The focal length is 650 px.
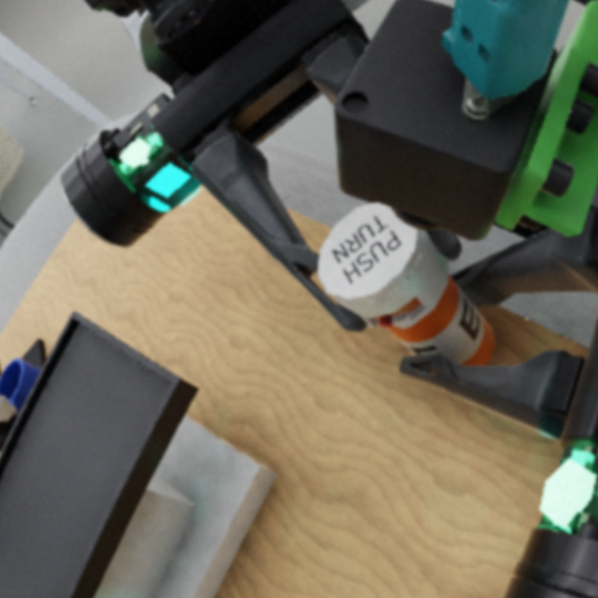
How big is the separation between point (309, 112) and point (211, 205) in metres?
0.77

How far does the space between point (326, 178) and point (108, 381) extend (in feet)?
0.77

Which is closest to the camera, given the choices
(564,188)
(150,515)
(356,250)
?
(564,188)

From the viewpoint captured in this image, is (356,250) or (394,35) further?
(356,250)

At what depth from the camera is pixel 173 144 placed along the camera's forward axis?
8.47 inches

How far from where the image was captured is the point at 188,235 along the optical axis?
36.4 cm

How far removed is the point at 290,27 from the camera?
0.659 feet

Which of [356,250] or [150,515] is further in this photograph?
[150,515]

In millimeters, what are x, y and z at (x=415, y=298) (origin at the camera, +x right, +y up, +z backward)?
(33, 0, -181)

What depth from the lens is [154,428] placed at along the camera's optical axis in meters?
0.20

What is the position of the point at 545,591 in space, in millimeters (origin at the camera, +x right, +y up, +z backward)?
(45, -55, -107)

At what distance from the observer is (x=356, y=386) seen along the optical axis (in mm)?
246

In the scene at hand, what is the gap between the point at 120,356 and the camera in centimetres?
23.0

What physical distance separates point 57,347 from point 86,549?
0.293 feet

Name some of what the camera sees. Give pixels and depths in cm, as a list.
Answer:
- magnifier stand (55,540): 20.7 cm
- white cap (368,248): 18.0 cm

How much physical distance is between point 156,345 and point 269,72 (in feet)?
0.56

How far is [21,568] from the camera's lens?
213 mm

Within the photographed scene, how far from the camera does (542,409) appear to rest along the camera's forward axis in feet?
0.47
